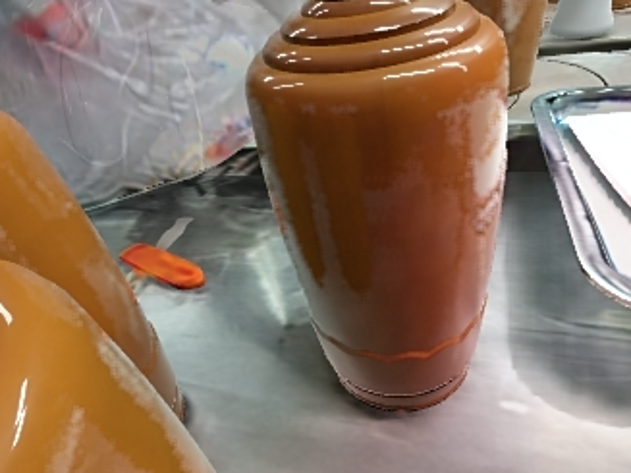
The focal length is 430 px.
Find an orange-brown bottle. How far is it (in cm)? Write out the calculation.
Position in the image: (388, 232)
Edges: (259, 153), (507, 153)
Span in pixels = 507 - 259 = 248 px
Actual span ≈ 7.7 cm
Distance from the camera = focal length × actual span / span in pixels = 430 × 7.7 / 248 = 13.4 cm
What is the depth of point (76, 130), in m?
0.36
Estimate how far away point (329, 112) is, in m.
0.11
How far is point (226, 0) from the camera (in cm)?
28.2
